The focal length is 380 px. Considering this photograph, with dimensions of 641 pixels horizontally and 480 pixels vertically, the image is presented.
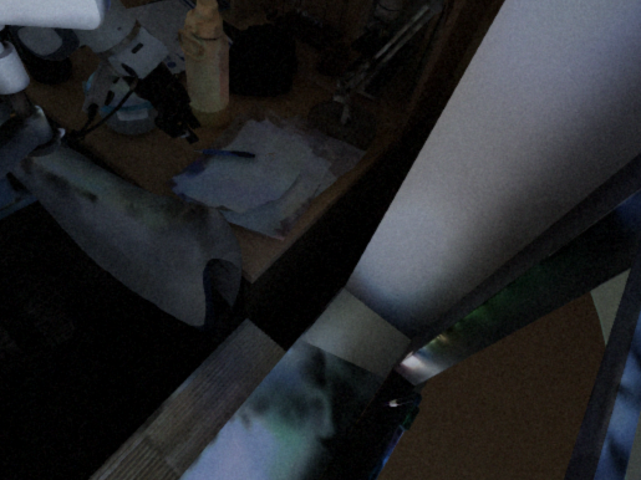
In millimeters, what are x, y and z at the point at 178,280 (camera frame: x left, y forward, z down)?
(238, 626, 68)

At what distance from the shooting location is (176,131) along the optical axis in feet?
2.331

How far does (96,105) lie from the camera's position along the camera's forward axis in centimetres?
63.3

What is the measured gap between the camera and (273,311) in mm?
1117

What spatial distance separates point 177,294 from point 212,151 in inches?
13.32

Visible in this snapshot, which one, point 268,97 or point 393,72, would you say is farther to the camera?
point 393,72

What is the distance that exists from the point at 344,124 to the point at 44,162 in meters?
0.638

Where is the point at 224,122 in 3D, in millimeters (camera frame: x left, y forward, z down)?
(233, 920, -283)

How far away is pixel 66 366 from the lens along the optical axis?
115.8 centimetres

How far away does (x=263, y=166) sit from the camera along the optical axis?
852mm

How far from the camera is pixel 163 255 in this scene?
1.956ft

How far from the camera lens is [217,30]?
29.27 inches

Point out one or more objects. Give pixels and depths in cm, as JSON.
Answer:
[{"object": "white papers", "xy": [215, 180], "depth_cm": 79.8}, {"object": "beige water bottle", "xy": [213, 71], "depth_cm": 79.4}, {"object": "grey cloth", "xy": [151, 259], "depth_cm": 61.3}]

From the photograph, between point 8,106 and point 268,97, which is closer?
point 8,106

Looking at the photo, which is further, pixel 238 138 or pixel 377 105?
pixel 377 105

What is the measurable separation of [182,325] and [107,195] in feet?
2.725

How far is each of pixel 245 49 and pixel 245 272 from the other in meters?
0.620

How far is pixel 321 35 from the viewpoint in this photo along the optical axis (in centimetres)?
115.5
